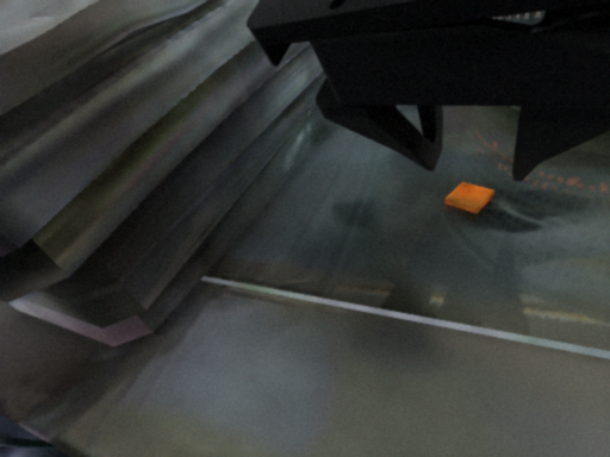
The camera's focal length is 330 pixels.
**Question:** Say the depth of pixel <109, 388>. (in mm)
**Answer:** 133

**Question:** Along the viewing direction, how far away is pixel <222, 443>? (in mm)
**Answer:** 107

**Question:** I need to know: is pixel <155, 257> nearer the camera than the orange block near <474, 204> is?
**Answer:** Yes

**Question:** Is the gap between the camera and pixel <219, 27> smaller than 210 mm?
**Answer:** Yes

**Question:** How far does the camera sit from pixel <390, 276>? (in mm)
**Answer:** 139

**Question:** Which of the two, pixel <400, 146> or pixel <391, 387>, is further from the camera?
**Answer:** pixel <400, 146>

